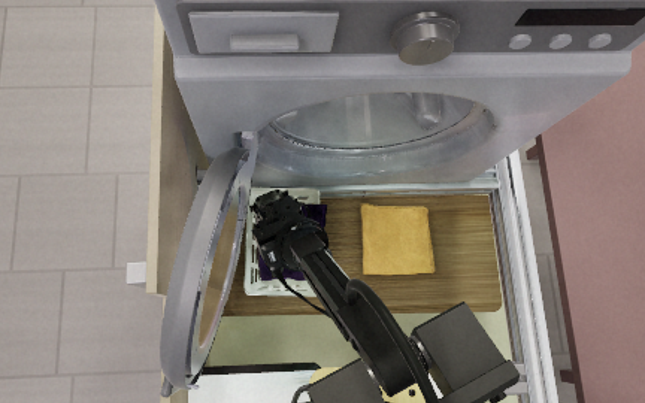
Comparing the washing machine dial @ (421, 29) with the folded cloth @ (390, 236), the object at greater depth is the folded cloth.
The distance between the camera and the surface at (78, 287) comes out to 1.5 m.
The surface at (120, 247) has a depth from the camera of 1.6 m.
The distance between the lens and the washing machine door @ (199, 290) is 0.4 m.
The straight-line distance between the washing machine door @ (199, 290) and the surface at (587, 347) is 0.7 m.
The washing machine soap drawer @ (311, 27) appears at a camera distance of 0.3 m.
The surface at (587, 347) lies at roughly 0.9 m from the camera.
